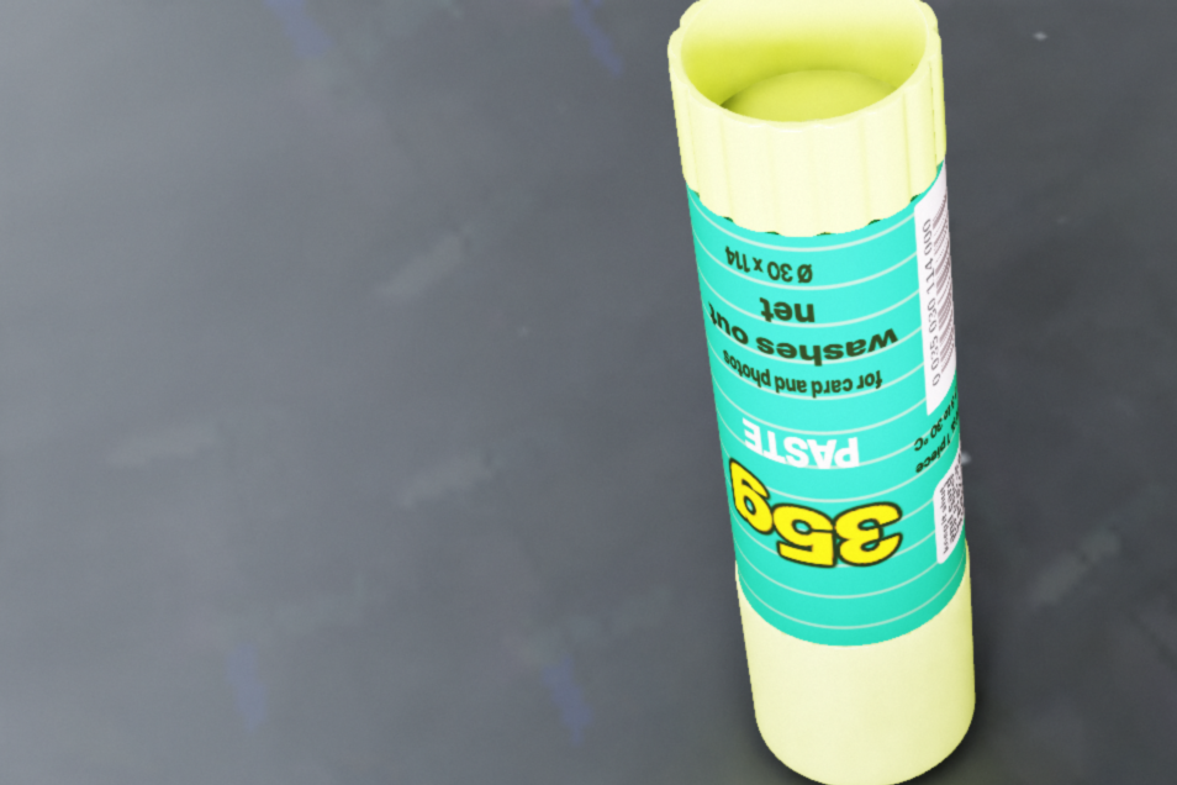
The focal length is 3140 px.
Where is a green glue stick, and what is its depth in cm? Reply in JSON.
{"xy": [808, 385], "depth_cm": 36.4}
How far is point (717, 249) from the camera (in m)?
0.355
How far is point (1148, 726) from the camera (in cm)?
42.4
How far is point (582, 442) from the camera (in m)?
0.469
